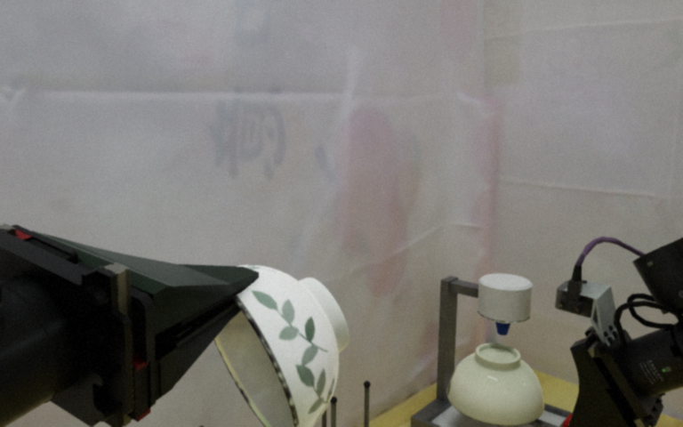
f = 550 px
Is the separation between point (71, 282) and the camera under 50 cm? yes
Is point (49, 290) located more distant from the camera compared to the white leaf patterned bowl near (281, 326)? no
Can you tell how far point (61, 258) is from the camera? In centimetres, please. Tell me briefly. Estimated at 24.2 cm.
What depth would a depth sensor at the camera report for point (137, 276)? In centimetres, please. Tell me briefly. Estimated at 25.1 cm.
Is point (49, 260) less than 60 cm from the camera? yes
